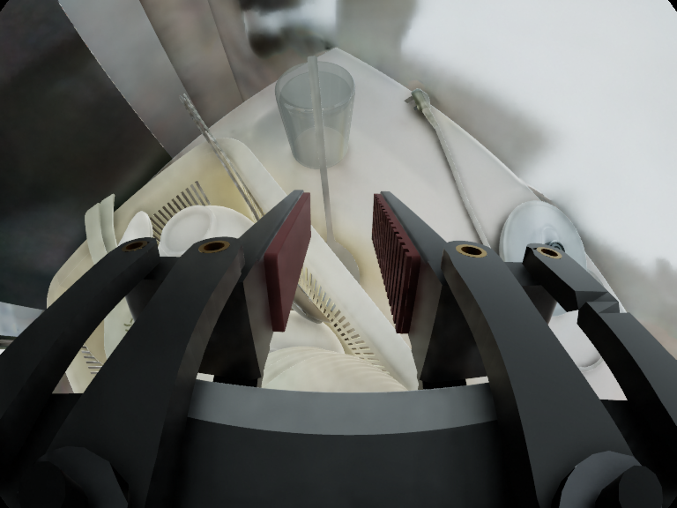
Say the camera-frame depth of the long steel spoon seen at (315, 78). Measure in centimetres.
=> roughly 22.3 centimetres
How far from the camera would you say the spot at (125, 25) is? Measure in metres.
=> roughly 0.405 metres
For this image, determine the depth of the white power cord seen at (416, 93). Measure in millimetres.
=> roughly 350 millimetres
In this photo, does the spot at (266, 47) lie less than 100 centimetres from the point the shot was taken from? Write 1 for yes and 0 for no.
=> 1
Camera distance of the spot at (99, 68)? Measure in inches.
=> roughly 6.9 inches
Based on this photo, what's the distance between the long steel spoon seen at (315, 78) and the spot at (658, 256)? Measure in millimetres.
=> roughly 458 millimetres
